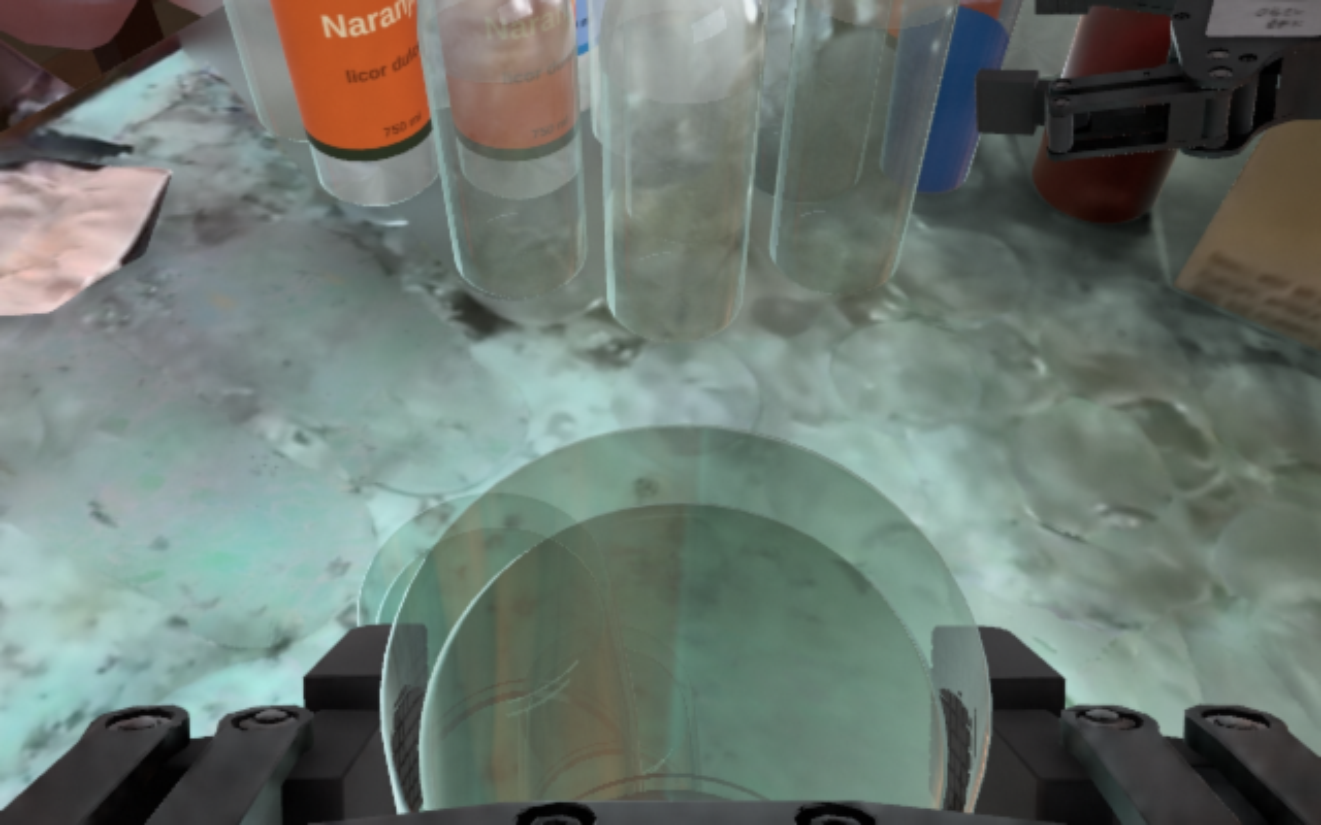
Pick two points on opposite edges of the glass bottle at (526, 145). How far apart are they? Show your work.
Actual span ≈ 6.9 cm
Endpoints: (435, 150), (581, 143)
Span in pixels = √((581 - 435)² + (150 - 143)²) = 146 px
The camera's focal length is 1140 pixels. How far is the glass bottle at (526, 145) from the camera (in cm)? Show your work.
Depth = focal length · actual span / span in pixels = 1140 · 6.9 / 146 = 53.9 cm
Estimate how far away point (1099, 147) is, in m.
0.338
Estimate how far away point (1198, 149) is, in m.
0.333
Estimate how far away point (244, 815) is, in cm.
7.5
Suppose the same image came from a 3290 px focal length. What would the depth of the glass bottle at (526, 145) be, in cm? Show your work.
Depth = focal length · actual span / span in pixels = 3290 · 6.9 / 146 = 155.5 cm
